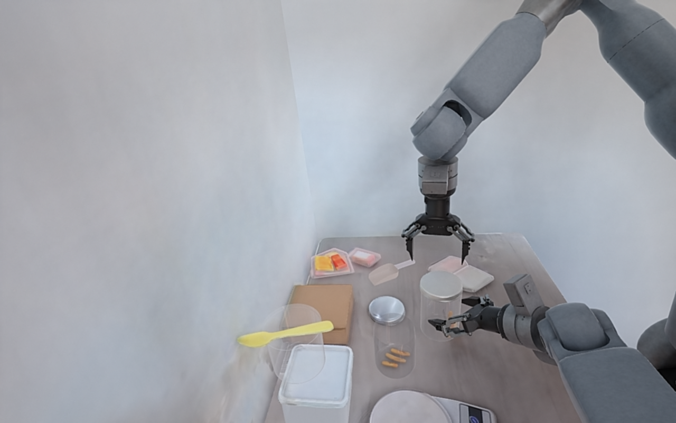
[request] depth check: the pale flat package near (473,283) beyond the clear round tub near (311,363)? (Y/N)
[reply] Y
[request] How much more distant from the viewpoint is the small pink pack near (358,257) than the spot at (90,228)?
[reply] 769 millimeters
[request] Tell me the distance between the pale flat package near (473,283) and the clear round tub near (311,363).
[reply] 533 millimeters
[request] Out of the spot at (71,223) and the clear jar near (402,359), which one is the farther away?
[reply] the clear jar near (402,359)
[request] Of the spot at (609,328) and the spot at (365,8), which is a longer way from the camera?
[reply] the spot at (365,8)
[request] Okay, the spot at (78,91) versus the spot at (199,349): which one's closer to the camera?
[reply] the spot at (78,91)
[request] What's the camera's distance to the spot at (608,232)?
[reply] 1140 millimeters
